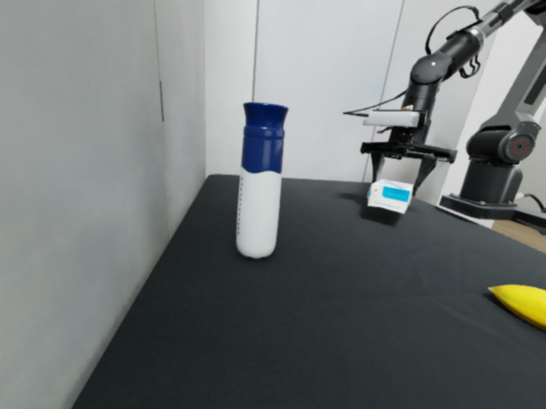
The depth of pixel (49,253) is 4.4 in.
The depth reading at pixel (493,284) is 10.5 in.
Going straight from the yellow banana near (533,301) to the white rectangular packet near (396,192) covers 8.3 in.
